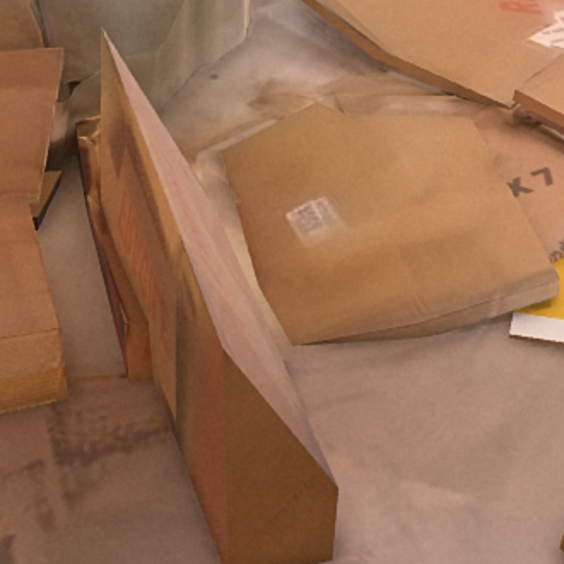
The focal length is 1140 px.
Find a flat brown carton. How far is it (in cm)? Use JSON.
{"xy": [311, 221], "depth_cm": 105.4}
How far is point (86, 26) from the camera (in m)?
1.041
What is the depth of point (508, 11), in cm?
141.1
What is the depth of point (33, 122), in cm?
98.4
